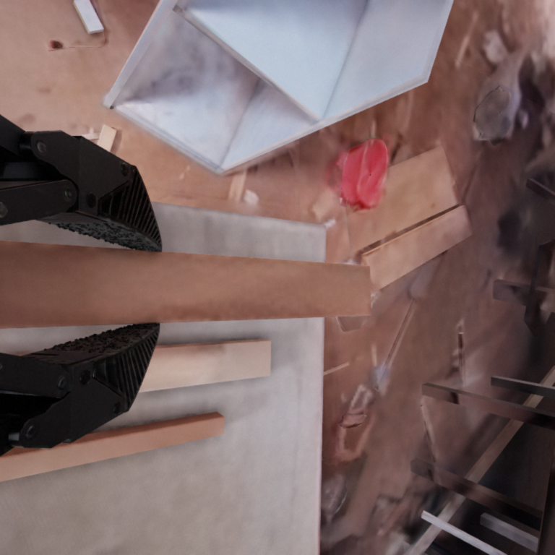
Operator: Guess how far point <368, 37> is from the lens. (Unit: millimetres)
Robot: It's about 850 millimetres away.
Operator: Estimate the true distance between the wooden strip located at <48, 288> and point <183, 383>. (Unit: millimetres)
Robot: Looks like 116 millimetres.
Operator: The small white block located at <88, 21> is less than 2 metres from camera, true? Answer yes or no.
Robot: yes
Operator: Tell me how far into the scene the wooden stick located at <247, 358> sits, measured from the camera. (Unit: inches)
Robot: Roughly 11.1 inches.
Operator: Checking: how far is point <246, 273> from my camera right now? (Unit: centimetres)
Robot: Somewhere near 22.1 centimetres.
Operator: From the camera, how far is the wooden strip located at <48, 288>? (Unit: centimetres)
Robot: It's 16.6 centimetres away.
